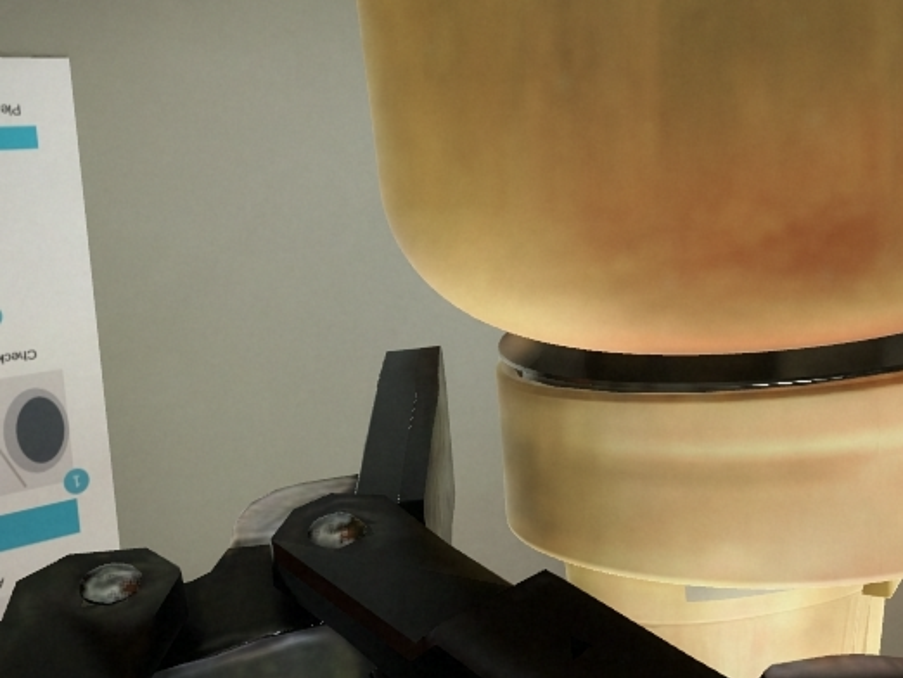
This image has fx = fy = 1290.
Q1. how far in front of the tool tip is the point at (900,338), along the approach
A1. roughly 1.2 cm

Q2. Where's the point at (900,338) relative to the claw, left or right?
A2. right

